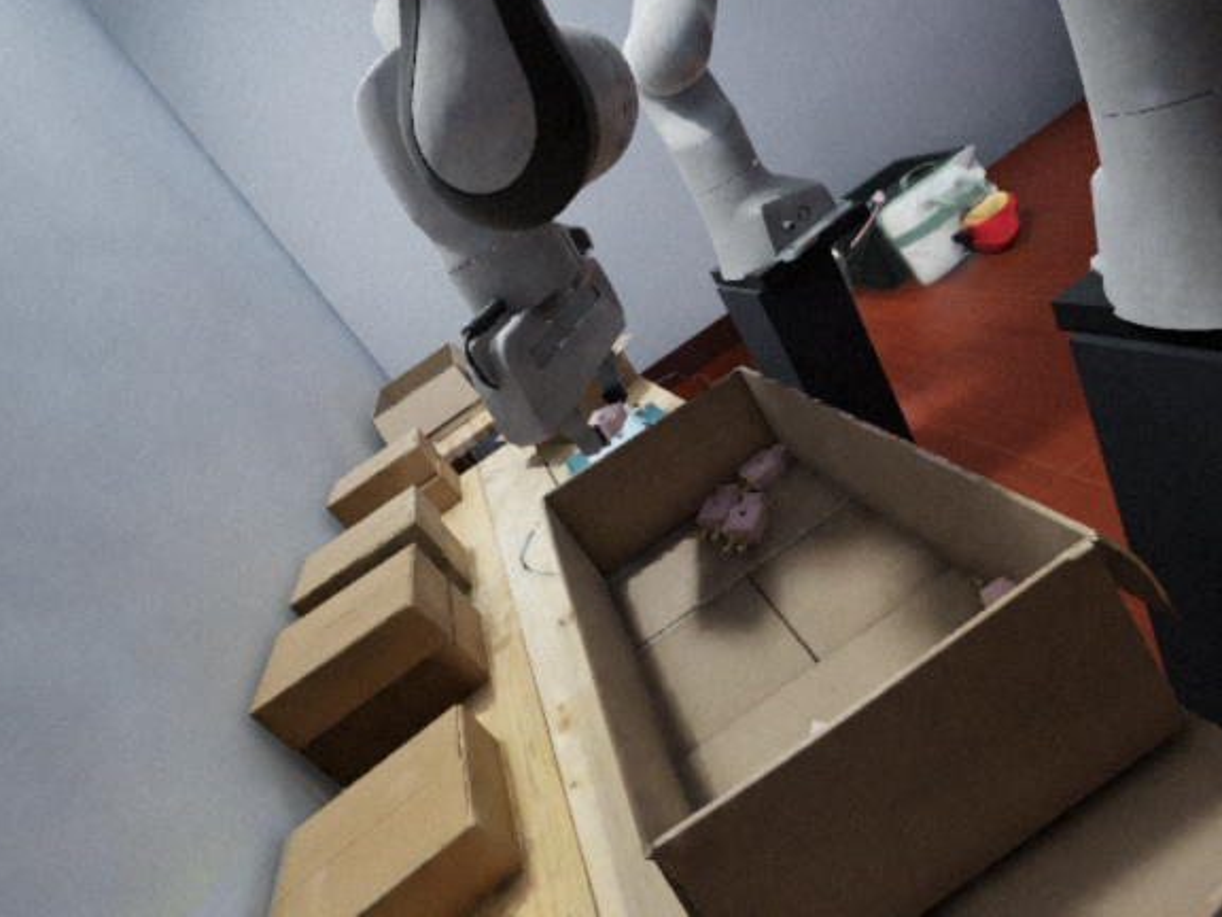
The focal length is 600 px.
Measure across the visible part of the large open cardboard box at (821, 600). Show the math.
True span ~ 33.9 cm
Opposite edges: (687, 399), (994, 860)
Span in the image = sqrt((994 - 687)**2 + (860 - 399)**2) = 554 px
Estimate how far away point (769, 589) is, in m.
0.417
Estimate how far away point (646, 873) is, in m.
0.312
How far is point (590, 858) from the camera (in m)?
0.334
